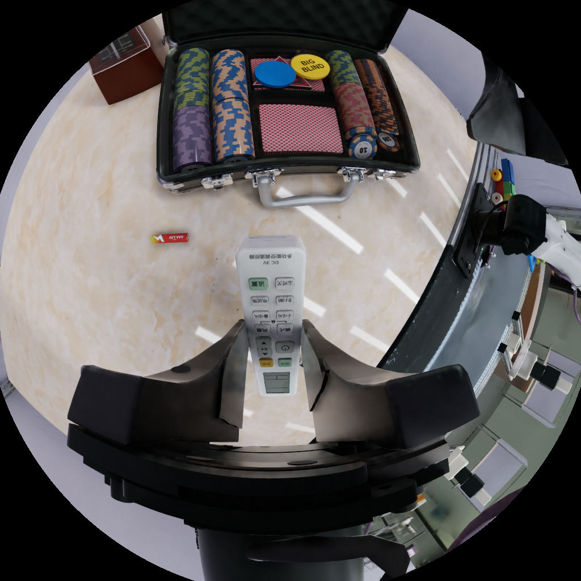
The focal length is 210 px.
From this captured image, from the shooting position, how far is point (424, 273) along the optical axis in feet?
0.92

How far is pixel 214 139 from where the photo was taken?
0.16 metres

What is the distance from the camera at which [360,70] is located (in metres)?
0.16

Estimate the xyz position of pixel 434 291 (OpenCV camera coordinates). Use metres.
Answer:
(0.237, 0.001, 0.290)

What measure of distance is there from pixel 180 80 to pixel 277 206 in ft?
0.62

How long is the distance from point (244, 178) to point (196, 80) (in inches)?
5.27

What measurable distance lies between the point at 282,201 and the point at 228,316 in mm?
140

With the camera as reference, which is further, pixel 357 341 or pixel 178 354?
pixel 357 341

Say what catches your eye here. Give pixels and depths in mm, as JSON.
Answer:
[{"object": "pink card deck", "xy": [273, 121], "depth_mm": 170}, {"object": "white remote control", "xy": [270, 333], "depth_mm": 129}]

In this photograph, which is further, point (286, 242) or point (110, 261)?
point (110, 261)

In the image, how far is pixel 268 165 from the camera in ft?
0.56

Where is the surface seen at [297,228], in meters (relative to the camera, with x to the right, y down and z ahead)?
(0.008, -0.069, 0.227)

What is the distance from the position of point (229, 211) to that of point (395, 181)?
0.725 feet

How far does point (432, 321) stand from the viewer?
304 millimetres

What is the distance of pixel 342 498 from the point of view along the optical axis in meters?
0.02

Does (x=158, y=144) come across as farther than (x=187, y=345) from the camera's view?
No

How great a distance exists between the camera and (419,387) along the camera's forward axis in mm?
31

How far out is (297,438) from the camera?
0.992ft
